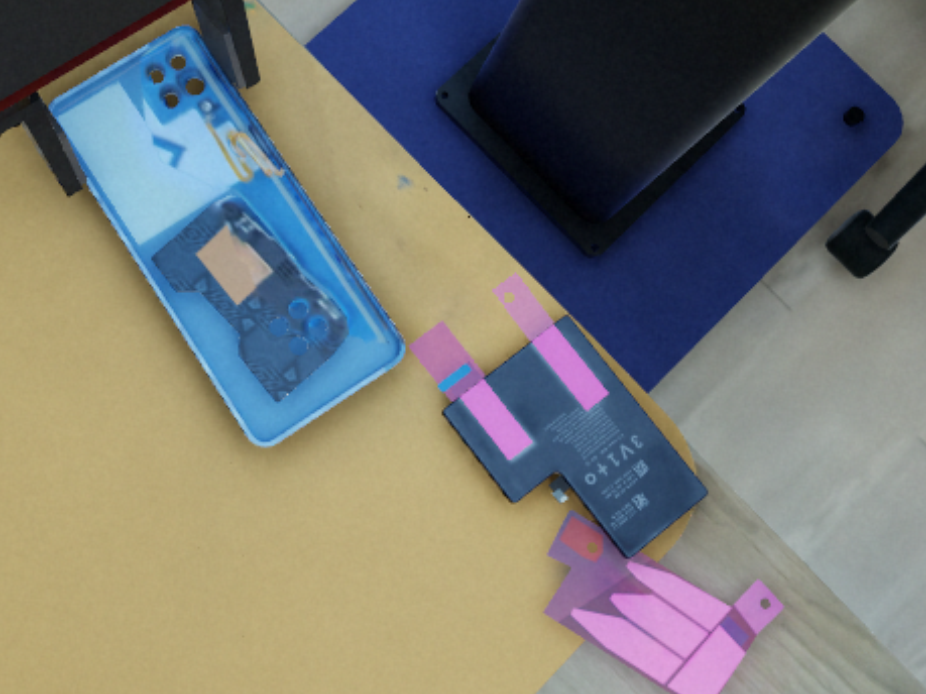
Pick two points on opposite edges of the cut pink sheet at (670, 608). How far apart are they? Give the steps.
Real span ≈ 8.4 cm
Edge pixels: (557, 536), (743, 655)
Apparent span = sqrt((743 - 557)^2 + (655 - 536)^2) = 221 px
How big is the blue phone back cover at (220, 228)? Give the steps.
Real span ≈ 16.4 cm
Edge pixels: (112, 64), (336, 404)
Apparent span = sqrt((336 - 112)^2 + (404 - 64)^2) = 407 px
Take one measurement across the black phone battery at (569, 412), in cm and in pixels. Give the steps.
Real span ≈ 6.6 cm
Edge pixels: (489, 476), (616, 375)
Apparent span = sqrt((616 - 489)^2 + (476 - 375)^2) = 162 px
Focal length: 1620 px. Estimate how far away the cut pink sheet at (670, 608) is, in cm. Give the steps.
Depth = focal length * real span / apparent span = 1620 * 8.4 / 221 = 61.6 cm
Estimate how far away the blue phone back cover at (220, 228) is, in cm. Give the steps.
Depth = focal length * real span / apparent span = 1620 * 16.4 / 407 = 65.3 cm
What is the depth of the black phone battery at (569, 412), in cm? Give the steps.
Depth = focal length * real span / apparent span = 1620 * 6.6 / 162 = 66.0 cm
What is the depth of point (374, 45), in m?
1.43
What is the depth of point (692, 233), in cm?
140.6
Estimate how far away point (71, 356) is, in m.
0.64
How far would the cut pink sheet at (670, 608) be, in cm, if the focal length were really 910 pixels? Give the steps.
Depth = focal length * real span / apparent span = 910 * 8.4 / 221 = 34.6 cm
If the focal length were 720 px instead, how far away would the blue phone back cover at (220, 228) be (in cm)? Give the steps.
Depth = focal length * real span / apparent span = 720 * 16.4 / 407 = 29.0 cm
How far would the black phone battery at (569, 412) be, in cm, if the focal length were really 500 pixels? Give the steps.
Depth = focal length * real span / apparent span = 500 * 6.6 / 162 = 20.4 cm
